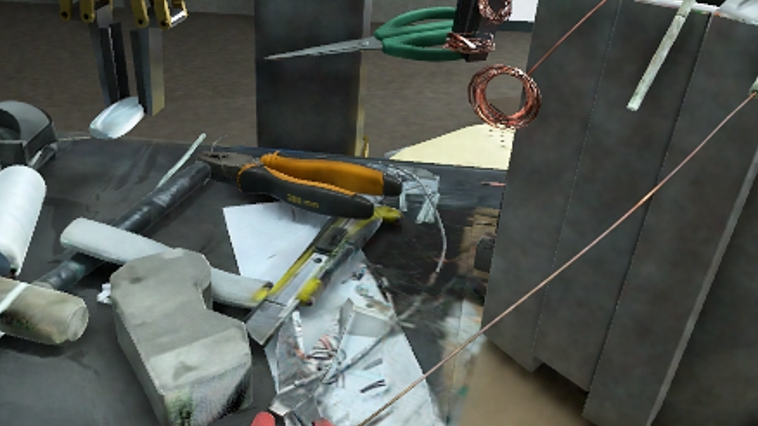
distance from camera to the red handled scissors near <263, 423> (centimeters):
34
distance from the grey block near <154, 324> to the red handled scissors near <263, 423> (centimeters):
8
the grey block near <154, 324> grasp width (centimeters):
6
